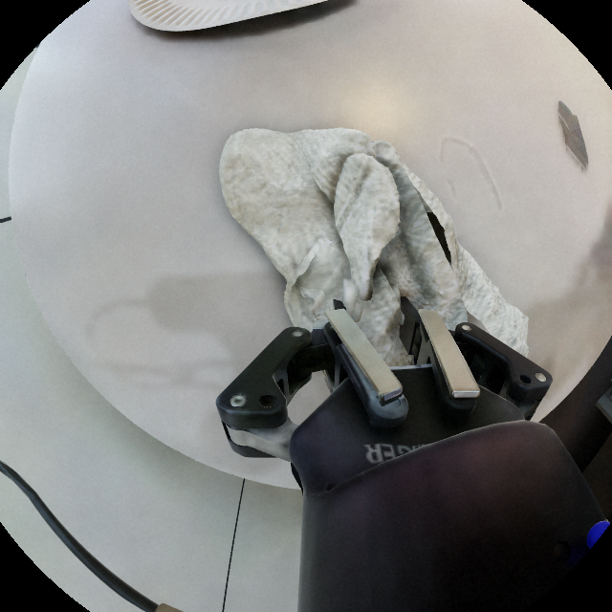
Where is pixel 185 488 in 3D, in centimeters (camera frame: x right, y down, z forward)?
(-29.9, 45.4, 48.2)

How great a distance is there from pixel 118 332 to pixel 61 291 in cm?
9.0

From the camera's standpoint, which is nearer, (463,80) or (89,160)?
(463,80)

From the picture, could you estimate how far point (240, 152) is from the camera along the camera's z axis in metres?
0.130

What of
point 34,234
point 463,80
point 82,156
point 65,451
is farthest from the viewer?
point 65,451

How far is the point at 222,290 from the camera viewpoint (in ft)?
0.613

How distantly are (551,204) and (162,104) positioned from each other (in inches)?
13.10

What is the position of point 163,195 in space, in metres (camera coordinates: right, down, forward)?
(-0.103, -0.080, 0.156)

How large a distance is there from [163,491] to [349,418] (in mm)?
625

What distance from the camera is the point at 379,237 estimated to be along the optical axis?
12.3 cm

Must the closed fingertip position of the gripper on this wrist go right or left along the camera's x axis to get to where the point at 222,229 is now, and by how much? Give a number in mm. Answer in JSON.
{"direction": "left", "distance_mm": 99}

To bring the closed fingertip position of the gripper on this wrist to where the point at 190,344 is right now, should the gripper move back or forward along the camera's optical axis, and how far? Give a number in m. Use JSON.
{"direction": "forward", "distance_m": 0.040}

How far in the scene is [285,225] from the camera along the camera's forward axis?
0.153 m

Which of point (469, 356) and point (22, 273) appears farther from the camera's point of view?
point (22, 273)

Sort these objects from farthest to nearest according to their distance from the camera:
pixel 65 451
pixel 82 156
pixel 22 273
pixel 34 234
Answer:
pixel 22 273
pixel 65 451
pixel 34 234
pixel 82 156

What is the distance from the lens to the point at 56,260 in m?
0.174

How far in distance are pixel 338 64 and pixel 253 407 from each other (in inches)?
7.91

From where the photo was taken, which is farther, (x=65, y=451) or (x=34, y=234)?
(x=65, y=451)

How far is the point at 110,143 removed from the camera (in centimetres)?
13.5

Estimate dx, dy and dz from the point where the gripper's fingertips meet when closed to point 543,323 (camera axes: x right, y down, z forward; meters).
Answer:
(0.217, 0.017, 0.027)

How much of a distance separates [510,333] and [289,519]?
101.4cm

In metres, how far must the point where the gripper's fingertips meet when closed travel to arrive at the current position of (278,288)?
0.065

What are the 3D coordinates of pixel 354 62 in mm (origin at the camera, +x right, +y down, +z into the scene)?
(32, -163, 116)

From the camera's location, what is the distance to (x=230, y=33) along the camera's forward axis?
0.104 metres

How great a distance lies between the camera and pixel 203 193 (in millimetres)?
157

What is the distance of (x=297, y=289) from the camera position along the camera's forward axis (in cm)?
17.0
